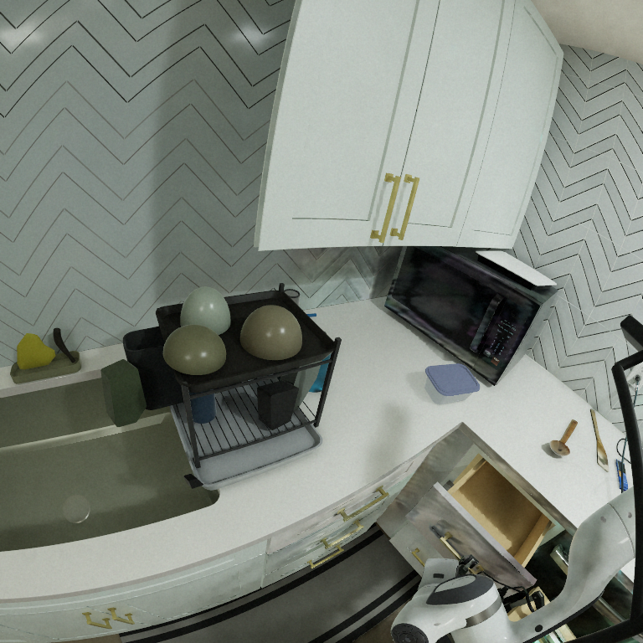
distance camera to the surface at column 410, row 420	76.7 centimeters
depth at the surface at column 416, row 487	101.1 centimeters
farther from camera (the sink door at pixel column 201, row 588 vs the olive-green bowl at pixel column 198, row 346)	The sink door
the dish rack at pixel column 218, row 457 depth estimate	56.2 centimeters
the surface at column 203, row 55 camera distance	51.2 centimeters
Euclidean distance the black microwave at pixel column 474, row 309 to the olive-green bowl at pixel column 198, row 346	82.7 centimeters
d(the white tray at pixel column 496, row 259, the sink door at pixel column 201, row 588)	131.7 centimeters
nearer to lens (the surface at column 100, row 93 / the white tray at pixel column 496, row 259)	The surface at column 100, row 93
